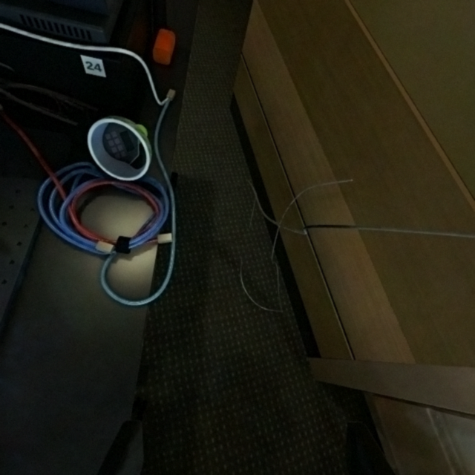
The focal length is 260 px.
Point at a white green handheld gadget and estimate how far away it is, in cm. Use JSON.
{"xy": [117, 153], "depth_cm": 41.2}
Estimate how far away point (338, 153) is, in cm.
74.8
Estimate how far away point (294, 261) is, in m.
1.090
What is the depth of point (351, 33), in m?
0.641
